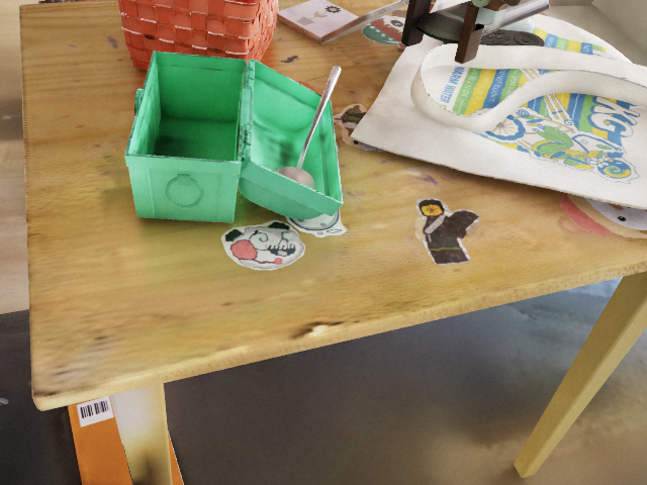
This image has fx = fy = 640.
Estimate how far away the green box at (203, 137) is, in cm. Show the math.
Physical span ~ 16.0 cm
Endpoints: (130, 133), (337, 145)
Span in pixels = sqrt((337 - 130)**2 + (145 - 133)**2) = 207 px
Depth = focal length * physical span / span in pixels = 640 * 16.0 / 207 = 49.5 cm
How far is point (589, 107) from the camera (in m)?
0.622
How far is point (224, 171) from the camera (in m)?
0.427
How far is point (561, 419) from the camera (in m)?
0.794
